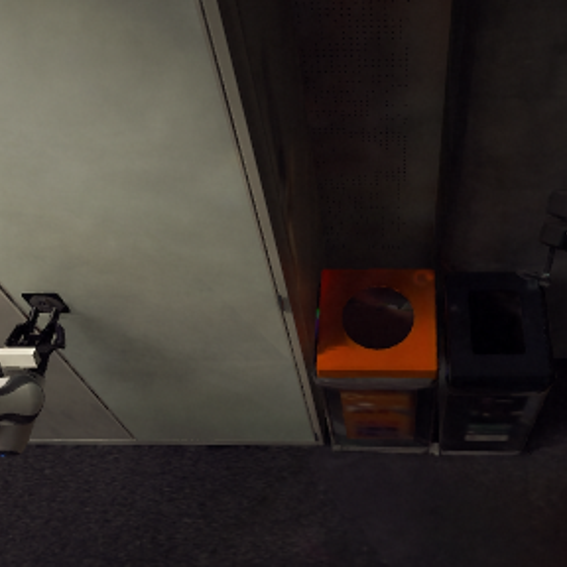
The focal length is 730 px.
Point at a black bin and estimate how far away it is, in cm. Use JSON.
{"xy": [534, 375], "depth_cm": 191.7}
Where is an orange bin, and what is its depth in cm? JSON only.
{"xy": [388, 418], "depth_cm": 223.5}
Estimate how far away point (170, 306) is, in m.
1.721
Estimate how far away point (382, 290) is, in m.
2.182
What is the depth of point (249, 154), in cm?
126.1
